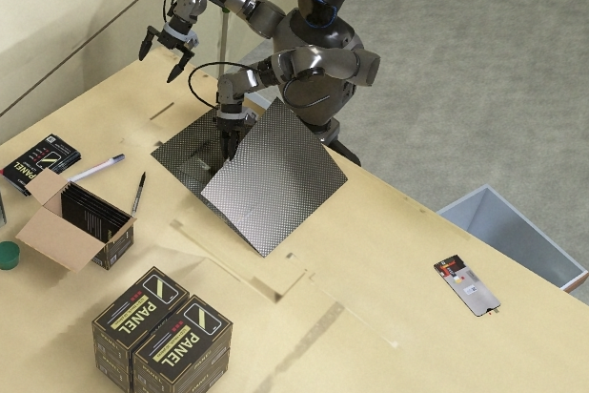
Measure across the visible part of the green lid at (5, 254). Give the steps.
True size ≈ 6.2 cm
Edge pixels: (5, 241), (5, 269)
Size in pixels = 269 − 241 = 28 px
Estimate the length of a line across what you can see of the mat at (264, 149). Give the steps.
True size ≈ 32.0 cm
Edge pixels: (207, 207), (298, 117)
Size in pixels = √((298 − 207)² + (207 − 117)²) = 128 px
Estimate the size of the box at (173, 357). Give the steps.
True size ≈ 18.6 cm
Edge pixels: (146, 387), (218, 310)
Size in pixels = √((218 − 146)² + (387 − 310)²) = 105 px
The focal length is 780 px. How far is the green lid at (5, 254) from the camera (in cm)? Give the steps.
Distance from the camera = focal length × true size ÷ size in pixels = 780 × 6.2 ÷ 28 = 172.7 cm
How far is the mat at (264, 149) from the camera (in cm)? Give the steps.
Distance from the camera = focal length × true size ÷ size in pixels = 780 × 32.0 ÷ 128 = 195.0 cm
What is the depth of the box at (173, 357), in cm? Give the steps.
Distance from the camera = focal length × true size ÷ size in pixels = 780 × 18.6 ÷ 105 = 138.2 cm
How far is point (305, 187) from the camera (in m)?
1.849
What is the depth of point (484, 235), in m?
2.664
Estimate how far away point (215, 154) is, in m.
1.943
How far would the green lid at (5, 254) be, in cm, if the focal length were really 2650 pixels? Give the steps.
Distance from the camera = focal length × true size ÷ size in pixels = 2650 × 6.2 ÷ 28 = 586.8 cm
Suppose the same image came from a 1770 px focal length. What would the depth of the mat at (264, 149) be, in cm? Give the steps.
Distance from the camera = focal length × true size ÷ size in pixels = 1770 × 32.0 ÷ 128 = 442.5 cm
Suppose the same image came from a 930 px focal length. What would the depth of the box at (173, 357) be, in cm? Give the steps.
Distance from the camera = focal length × true size ÷ size in pixels = 930 × 18.6 ÷ 105 = 164.7 cm
